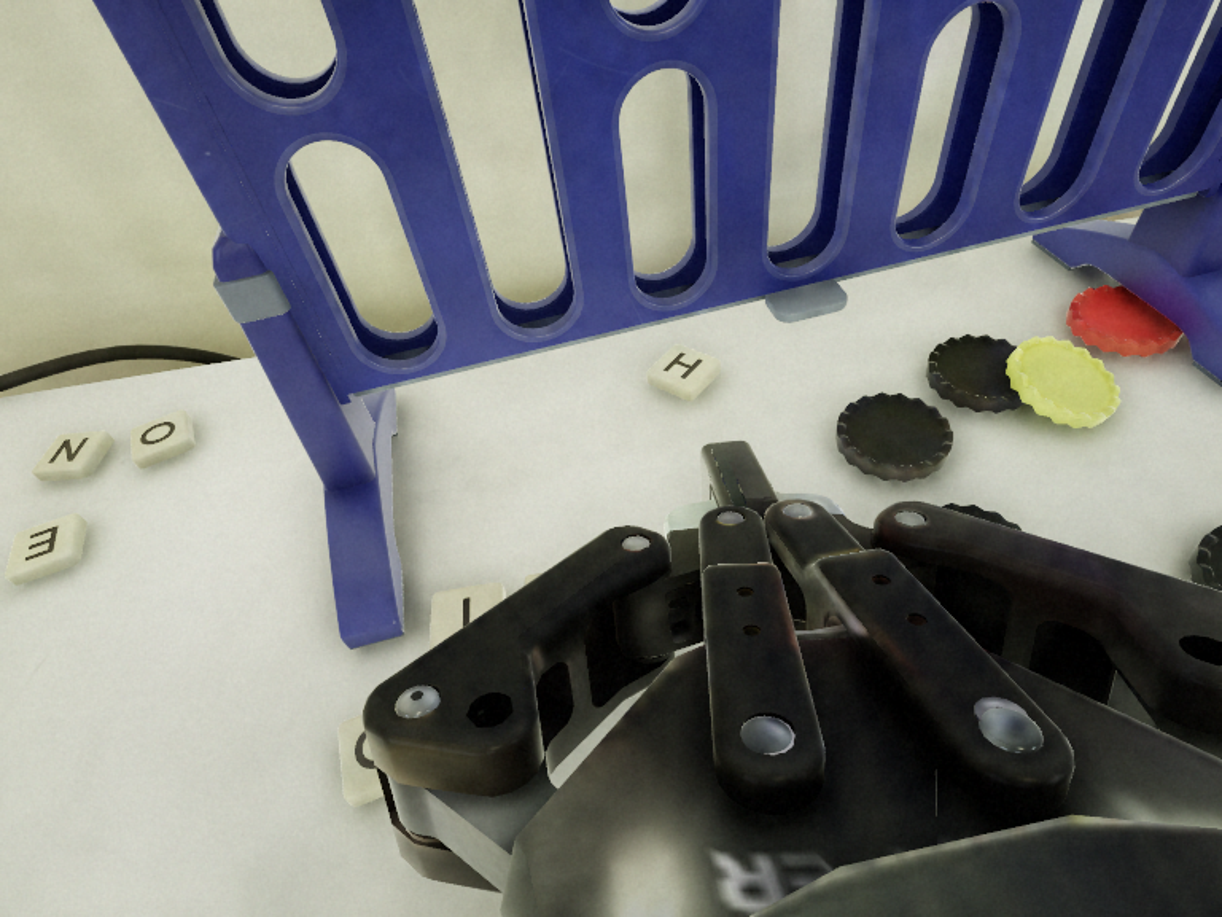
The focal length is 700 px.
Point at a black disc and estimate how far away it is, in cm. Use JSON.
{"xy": [895, 448], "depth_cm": 20.4}
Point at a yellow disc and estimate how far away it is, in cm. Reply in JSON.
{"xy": [1055, 395], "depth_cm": 20.5}
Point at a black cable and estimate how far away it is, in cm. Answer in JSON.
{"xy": [132, 349], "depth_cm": 28.9}
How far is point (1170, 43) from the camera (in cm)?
16.3
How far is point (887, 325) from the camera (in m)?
0.249
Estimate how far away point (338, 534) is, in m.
0.188
